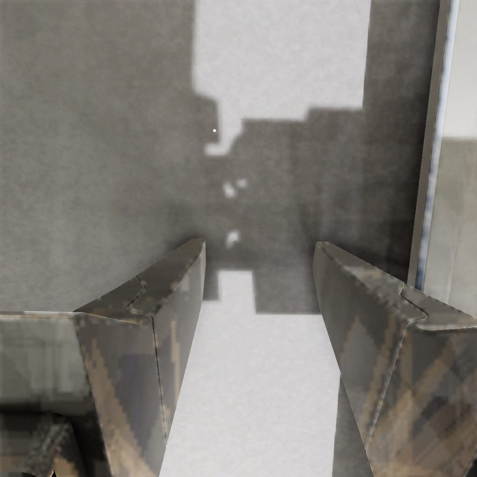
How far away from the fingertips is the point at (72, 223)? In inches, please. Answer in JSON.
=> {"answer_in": 2.5}
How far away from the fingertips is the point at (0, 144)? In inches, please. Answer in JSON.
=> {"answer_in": 3.6}
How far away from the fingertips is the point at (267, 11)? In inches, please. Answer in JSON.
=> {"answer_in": 2.9}
